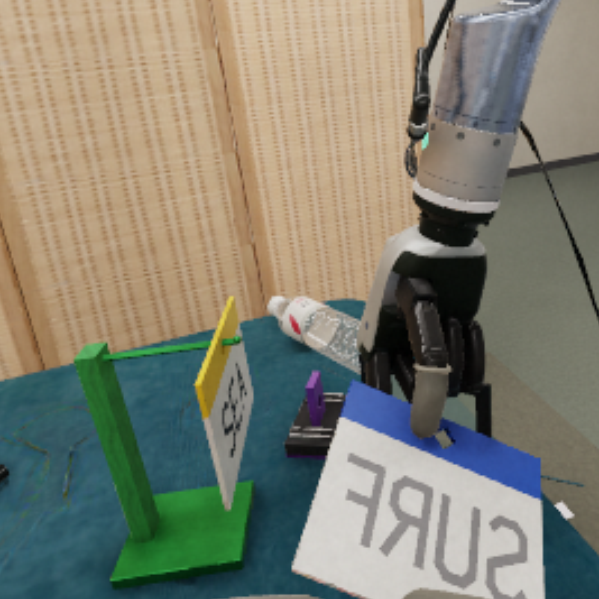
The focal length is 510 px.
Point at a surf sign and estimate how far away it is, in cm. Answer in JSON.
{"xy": [436, 519], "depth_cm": 27.5}
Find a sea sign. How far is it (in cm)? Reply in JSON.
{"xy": [229, 418], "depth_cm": 39.3}
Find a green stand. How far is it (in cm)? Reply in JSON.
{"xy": [203, 535], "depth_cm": 43.9}
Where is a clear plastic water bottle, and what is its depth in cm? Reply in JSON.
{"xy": [337, 333], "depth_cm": 66.0}
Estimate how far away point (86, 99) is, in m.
1.010
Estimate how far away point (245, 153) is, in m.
1.161
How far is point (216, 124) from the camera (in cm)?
112.1
